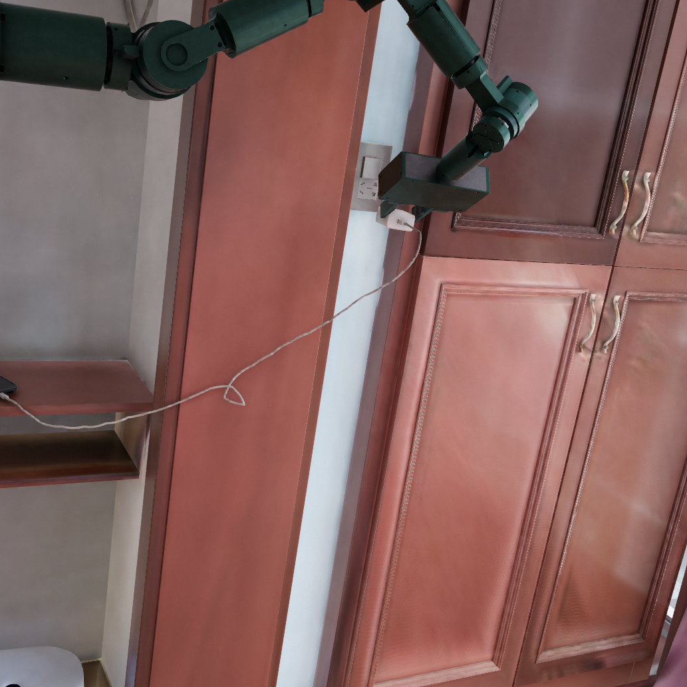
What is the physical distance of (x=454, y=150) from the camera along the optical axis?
136.6 cm

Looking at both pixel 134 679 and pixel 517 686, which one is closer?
pixel 134 679

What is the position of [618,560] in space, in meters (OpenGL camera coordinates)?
(0.648, -0.513, -2.198)

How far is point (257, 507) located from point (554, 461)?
0.670m

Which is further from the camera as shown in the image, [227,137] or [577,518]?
[577,518]

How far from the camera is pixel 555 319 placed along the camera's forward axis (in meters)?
1.872

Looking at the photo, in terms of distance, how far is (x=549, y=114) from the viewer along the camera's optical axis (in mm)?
1708

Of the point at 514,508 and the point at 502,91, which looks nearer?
the point at 502,91

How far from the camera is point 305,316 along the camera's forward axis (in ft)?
5.297

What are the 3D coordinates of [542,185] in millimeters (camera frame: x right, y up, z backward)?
(370, 293, -1753)

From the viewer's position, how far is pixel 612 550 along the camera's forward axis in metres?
2.177

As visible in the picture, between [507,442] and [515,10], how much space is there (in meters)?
0.832

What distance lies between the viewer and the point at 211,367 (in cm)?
156.8

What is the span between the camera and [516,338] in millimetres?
1842

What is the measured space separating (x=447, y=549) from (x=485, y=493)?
139 mm

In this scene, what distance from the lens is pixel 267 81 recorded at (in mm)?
1454

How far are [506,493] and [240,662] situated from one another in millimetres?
640
